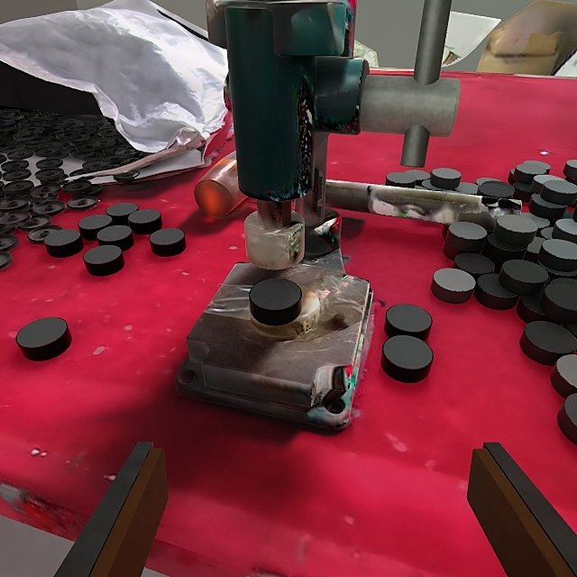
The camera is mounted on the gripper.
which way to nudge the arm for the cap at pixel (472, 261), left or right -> right
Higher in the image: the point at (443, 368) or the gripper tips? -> the point at (443, 368)
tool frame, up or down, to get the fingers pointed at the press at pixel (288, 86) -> up
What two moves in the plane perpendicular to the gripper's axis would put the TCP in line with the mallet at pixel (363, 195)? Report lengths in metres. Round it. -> 0.07 to the right, 0.04 up
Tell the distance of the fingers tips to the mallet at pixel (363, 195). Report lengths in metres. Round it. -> 0.38
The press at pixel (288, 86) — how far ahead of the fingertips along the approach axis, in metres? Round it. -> 0.14
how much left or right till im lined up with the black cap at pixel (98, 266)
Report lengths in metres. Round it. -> 0.18 to the left
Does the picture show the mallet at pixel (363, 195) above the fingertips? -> yes
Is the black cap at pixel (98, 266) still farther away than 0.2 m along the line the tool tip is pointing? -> yes
